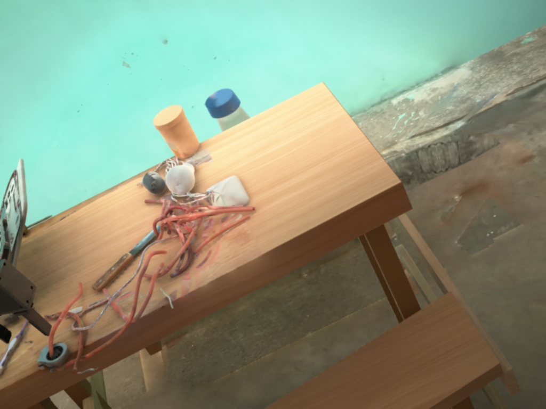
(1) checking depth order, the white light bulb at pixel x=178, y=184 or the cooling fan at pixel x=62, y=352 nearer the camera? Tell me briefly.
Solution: The cooling fan, I think.
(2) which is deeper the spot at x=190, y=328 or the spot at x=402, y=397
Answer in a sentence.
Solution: The spot at x=190, y=328, it's more distant.
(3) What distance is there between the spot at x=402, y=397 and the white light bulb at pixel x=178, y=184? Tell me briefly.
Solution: Approximately 60 centimeters.
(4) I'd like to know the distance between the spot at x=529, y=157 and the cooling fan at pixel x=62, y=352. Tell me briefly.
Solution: Approximately 159 centimeters.
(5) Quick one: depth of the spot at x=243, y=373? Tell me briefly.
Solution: Estimated at 225 centimeters.
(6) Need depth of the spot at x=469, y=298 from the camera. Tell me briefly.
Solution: Roughly 212 centimeters.
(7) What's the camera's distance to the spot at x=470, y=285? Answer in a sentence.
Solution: Its depth is about 216 centimeters.
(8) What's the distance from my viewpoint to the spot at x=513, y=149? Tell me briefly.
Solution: Looks like 250 centimeters.
